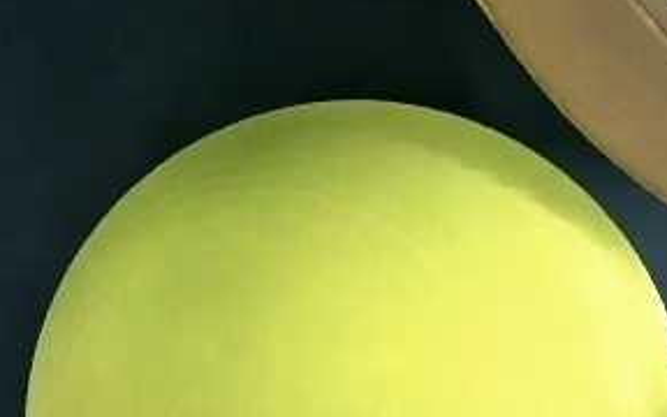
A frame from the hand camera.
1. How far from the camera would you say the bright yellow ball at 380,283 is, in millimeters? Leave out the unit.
136
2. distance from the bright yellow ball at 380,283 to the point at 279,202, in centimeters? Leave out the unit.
1.2
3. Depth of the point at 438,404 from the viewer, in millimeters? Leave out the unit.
133
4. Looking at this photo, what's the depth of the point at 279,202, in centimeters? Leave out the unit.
14.2
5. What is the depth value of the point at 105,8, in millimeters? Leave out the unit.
186
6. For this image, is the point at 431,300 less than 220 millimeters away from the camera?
Yes.
